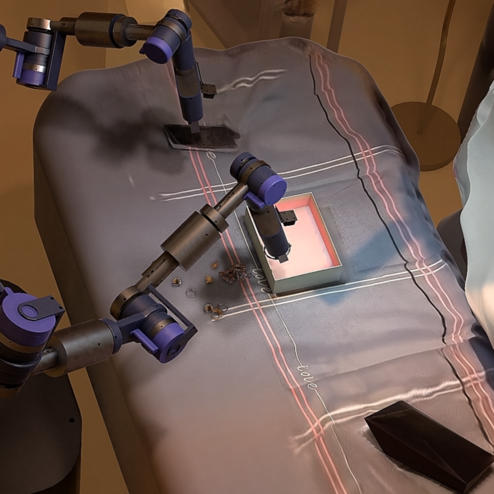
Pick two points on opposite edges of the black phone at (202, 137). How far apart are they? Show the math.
Real size ≈ 15.3 cm
Edges: (166, 135), (234, 140)
Size in pixels = sqrt((234 - 166)^2 + (140 - 135)^2) = 68 px
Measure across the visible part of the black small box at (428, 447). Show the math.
Real size ≈ 24.1 cm
Edges: (372, 413), (478, 478)
Size in pixels = sqrt((478 - 372)^2 + (478 - 413)^2) = 124 px
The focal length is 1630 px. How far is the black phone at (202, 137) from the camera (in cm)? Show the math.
Depth = focal length * real size / size in pixels = 1630 * 15.3 / 68 = 366.8 cm
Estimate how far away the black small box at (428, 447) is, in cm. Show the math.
Depth = focal length * real size / size in pixels = 1630 * 24.1 / 124 = 316.8 cm
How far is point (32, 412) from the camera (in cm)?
356.8
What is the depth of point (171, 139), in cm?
364.5
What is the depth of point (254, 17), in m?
4.696
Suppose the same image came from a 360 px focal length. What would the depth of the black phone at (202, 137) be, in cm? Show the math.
Depth = focal length * real size / size in pixels = 360 * 15.3 / 68 = 81.0 cm
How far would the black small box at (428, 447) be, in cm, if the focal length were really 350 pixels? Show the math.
Depth = focal length * real size / size in pixels = 350 * 24.1 / 124 = 68.0 cm
